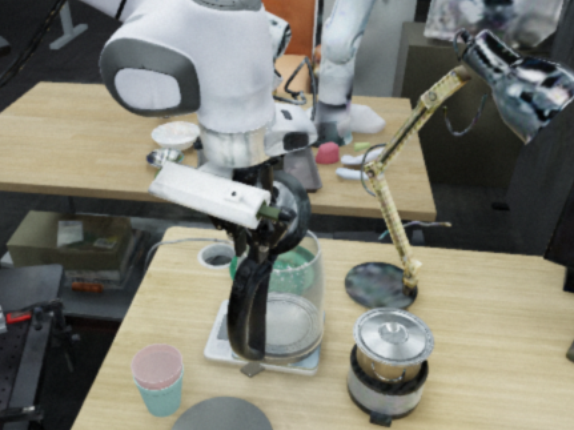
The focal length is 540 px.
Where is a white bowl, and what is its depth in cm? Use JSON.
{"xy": [171, 137], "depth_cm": 183.1}
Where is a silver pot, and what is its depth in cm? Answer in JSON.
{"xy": [368, 365], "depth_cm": 83.0}
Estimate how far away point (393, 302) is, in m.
1.060
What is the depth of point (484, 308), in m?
1.068
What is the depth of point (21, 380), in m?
0.953
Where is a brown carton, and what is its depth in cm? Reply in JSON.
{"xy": [91, 244], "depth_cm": 204.8}
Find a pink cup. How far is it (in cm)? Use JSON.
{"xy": [149, 373], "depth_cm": 87.0}
